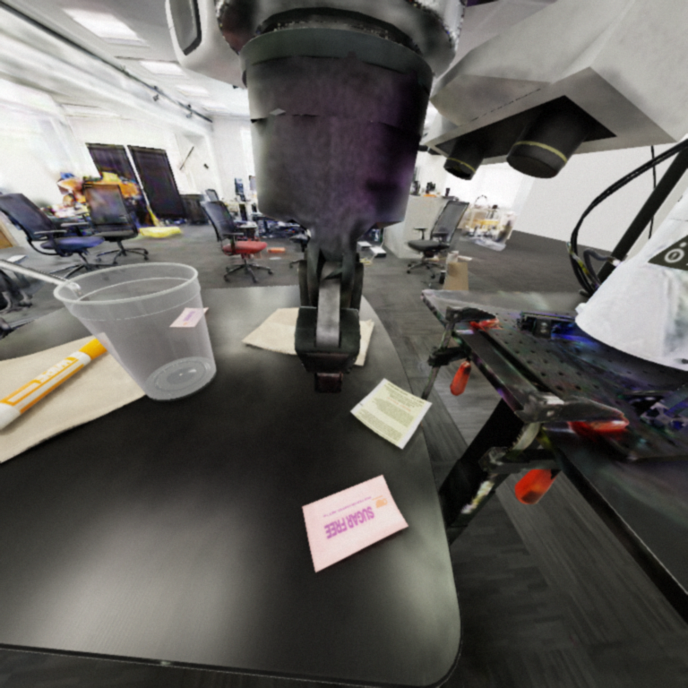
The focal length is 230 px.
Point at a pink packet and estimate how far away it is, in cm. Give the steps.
Position in the image: (356, 515)
Edges: (308, 539), (392, 498)
Apparent span = sqrt((392 - 308)**2 + (539 - 498)**2) = 93 px
True span ~ 6.1 cm
Distance = focal length * true span / apparent span = 230 * 6.1 / 93 = 15.1 cm
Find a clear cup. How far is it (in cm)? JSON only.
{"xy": [176, 347], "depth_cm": 19.9}
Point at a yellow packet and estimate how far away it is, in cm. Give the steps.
Position in the image: (399, 406)
Edges: (367, 395), (417, 426)
Apparent span = sqrt((417 - 367)**2 + (426 - 395)**2) = 59 px
True span ~ 5.6 cm
Distance = focal length * true span / apparent span = 230 * 5.6 / 59 = 21.8 cm
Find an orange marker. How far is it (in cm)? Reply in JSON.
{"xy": [55, 375], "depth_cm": 22.9}
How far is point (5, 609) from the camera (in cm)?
11.7
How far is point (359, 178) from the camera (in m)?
0.08
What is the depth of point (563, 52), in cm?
6.1
